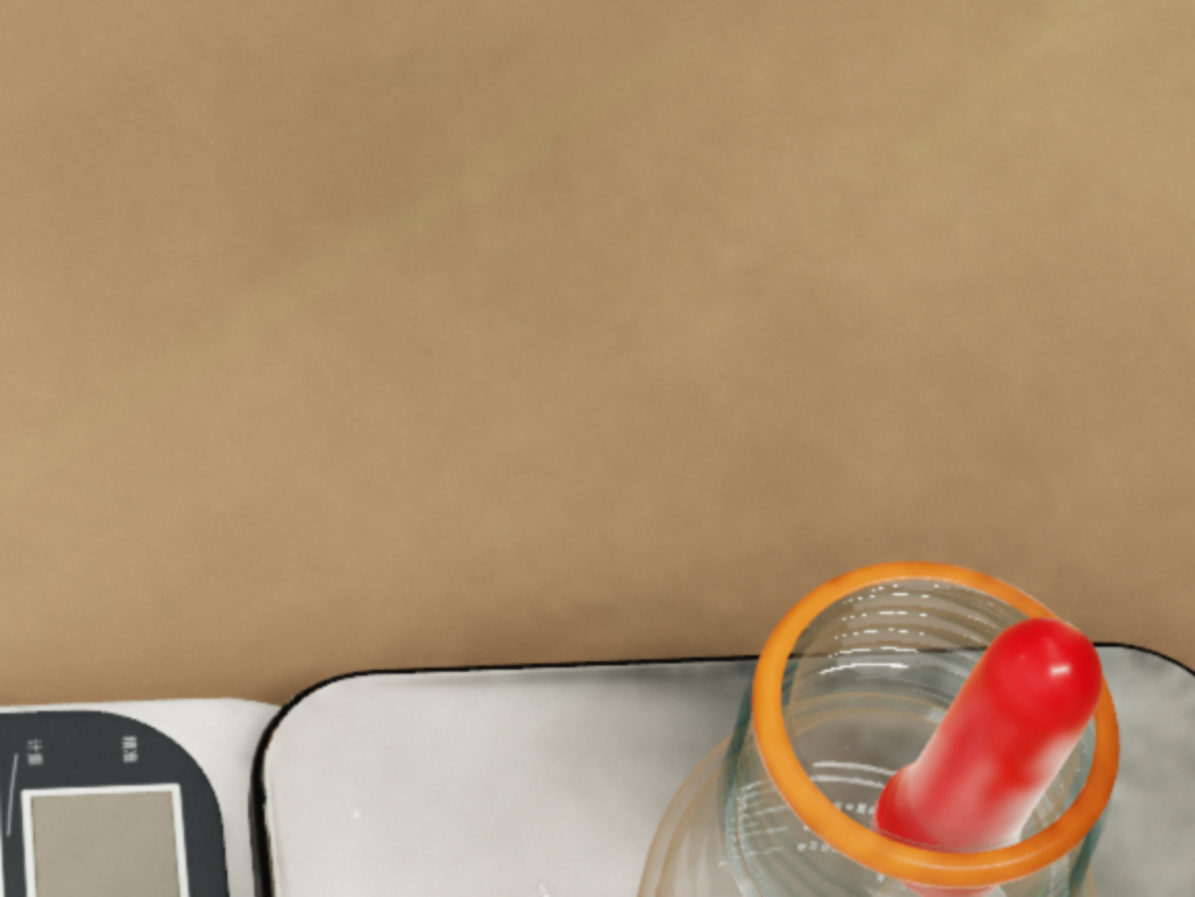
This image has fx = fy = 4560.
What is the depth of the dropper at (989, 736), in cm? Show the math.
Actual size ≈ 1.4 cm
Opposite edges: (949, 706), (1050, 782)
Apparent size = √((1050 - 949)² + (782 - 706)²) = 126 px
Distance = focal length · actual size / apparent size = 4560 · 1.4 / 126 = 50.7 cm
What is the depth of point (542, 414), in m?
0.710
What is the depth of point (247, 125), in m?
0.746
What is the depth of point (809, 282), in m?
0.729
